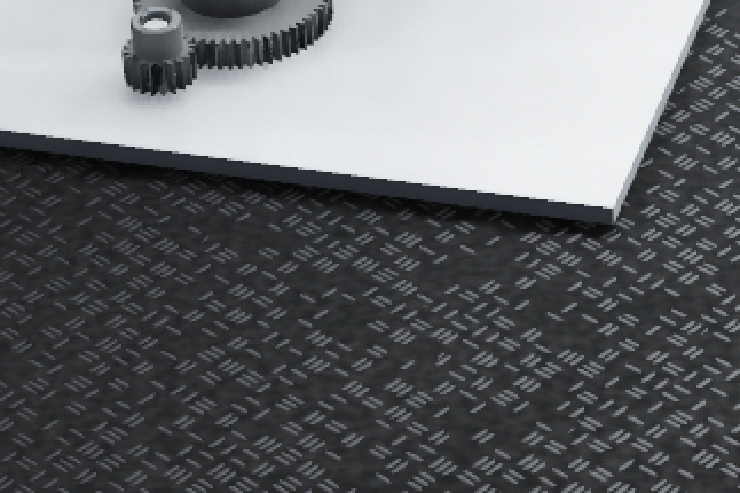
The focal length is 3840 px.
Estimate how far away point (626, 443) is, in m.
1.04
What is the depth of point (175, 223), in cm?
113.0
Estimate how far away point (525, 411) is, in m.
1.05
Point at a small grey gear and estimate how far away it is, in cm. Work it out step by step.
Location: (168, 44)
Opposite edges: (159, 6), (159, 91)
Size in pixels = 91 - 6 = 85 px
Physical size ≈ 2.6 cm
Depth = focal length * physical size / size in pixels = 3840 * 2.6 / 85 = 117.5 cm
